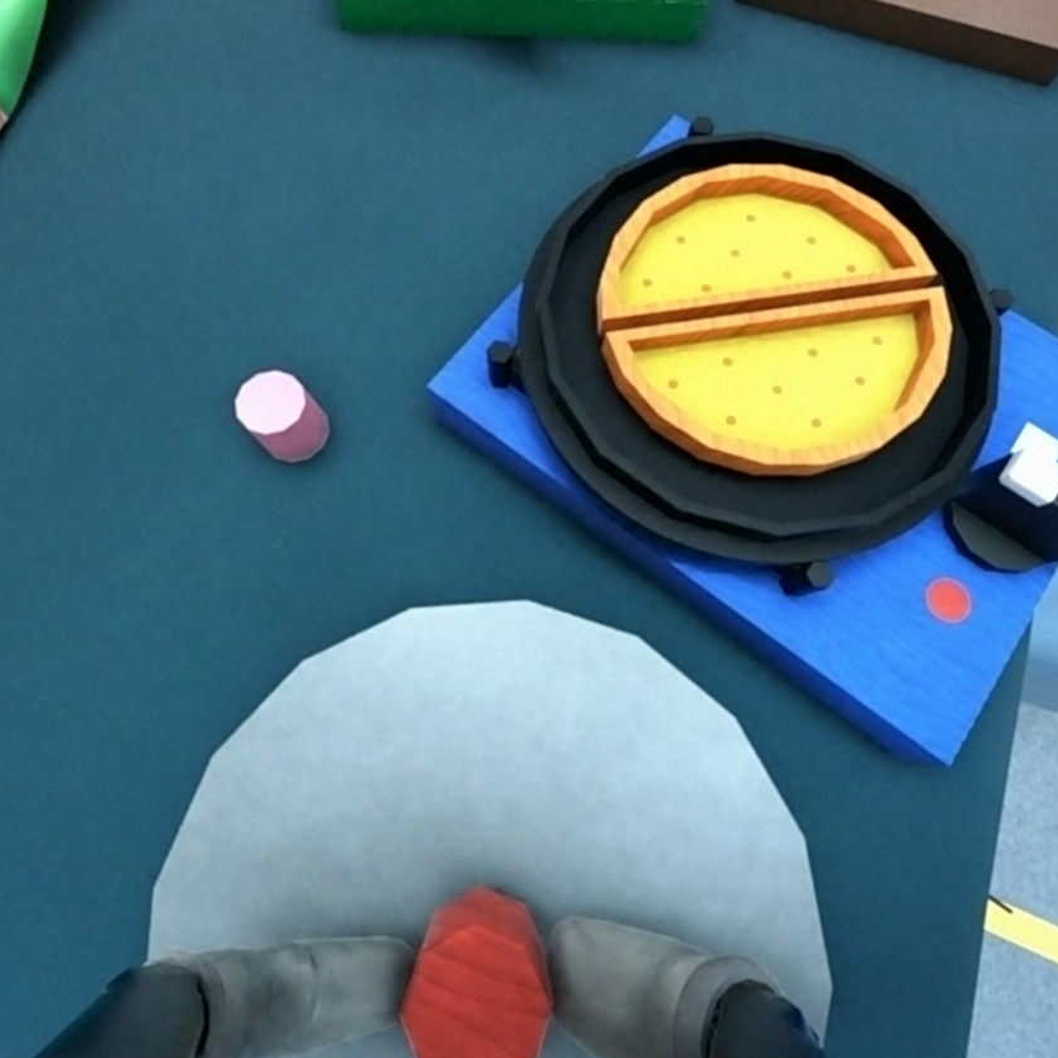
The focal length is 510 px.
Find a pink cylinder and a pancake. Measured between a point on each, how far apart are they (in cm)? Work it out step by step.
Pink cylinder: pixel (269, 395), depth ≈ 18.2 cm
Pancake: pixel (730, 362), depth ≈ 16.4 cm
Offset in the image plane ≈ 15.6 cm
Depth offset = 18.2 - 16.4 = 1.8 cm
Distance = √(offset in the image plane² + depth offset²) = √(15.6² + 1.8²) = 15.7 cm
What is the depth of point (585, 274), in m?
0.18
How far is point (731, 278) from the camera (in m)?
0.17
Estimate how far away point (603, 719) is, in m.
0.13
